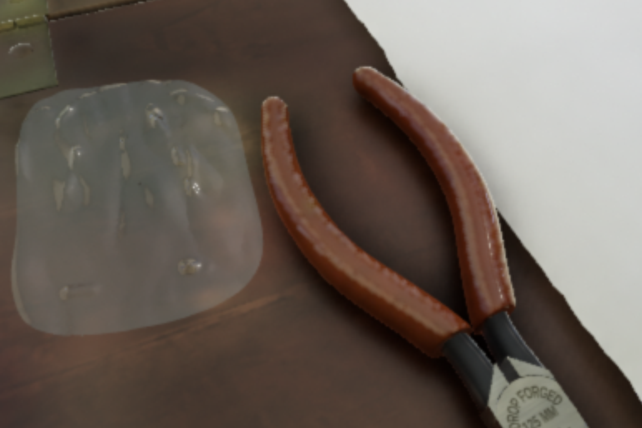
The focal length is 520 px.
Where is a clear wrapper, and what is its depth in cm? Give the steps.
Position in the image: (105, 240)
Opposite edges: (16, 219), (254, 192)
Apparent size = √((254 - 16)² + (219 - 192)²) = 240 px
Real size ≈ 5.5 cm
Depth = focal length · real size / apparent size = 520 · 5.5 / 240 = 11.9 cm
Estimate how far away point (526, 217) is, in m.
0.13
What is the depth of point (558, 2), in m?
0.17
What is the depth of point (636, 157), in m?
0.14
